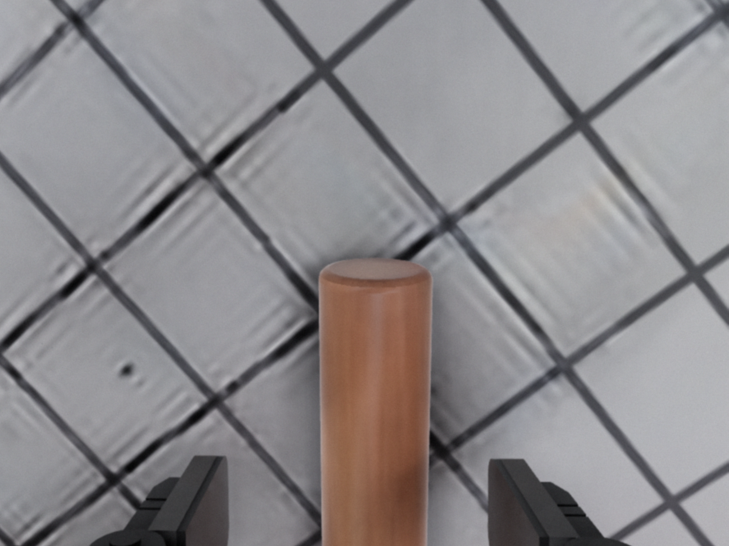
[request] The spot at (228,268) closer than 20 cm to the fingertips?
[reply] yes
[request] What vertical correction in the tool frame aligns the tool tip with the spot at (514,249)? Answer in a sentence.
[reply] Go 5.5 cm up.
[request] How far off is the spot at (488,373) from the hand's fingertips? Answer in a sentence.
[reply] The gap is 4.9 cm.
